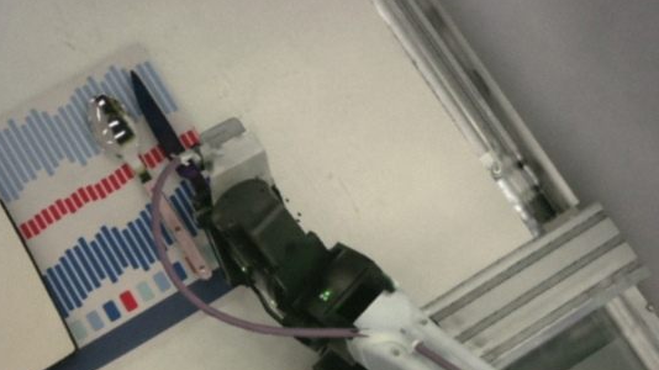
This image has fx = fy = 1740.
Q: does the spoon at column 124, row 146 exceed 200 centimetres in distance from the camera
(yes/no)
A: no
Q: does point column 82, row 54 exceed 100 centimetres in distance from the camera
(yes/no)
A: yes
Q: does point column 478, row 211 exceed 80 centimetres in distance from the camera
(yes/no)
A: yes
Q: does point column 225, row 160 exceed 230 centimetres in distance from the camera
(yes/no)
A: no
